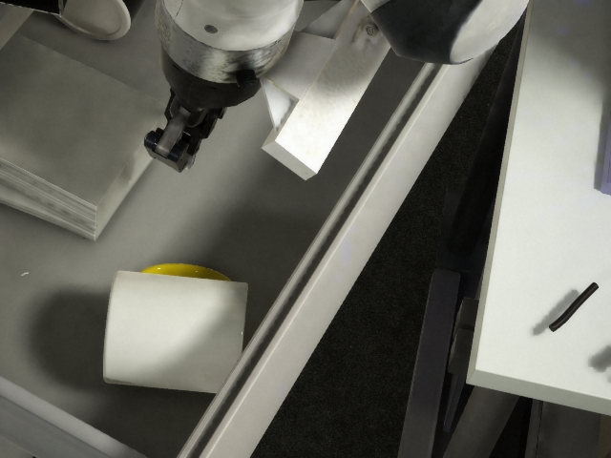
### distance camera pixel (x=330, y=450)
Approx. 1.82 meters.

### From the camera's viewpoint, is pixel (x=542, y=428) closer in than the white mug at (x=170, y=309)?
Nope.

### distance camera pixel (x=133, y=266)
Approx. 1.13 meters.

